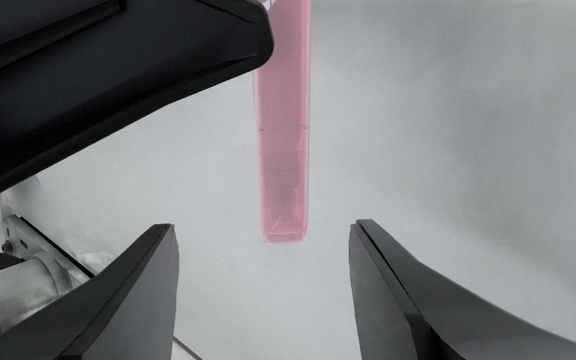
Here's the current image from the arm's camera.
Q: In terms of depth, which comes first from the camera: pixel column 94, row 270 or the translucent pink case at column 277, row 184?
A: translucent pink case at column 277, row 184
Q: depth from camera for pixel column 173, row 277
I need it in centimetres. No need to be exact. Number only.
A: 14
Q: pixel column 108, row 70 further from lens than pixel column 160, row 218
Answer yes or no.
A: no
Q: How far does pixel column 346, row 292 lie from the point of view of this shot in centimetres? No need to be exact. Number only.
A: 36
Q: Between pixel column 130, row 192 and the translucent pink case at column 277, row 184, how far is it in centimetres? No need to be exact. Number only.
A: 35
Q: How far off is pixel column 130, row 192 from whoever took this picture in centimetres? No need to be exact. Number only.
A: 49
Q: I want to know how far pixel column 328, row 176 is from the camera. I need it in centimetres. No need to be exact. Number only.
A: 34
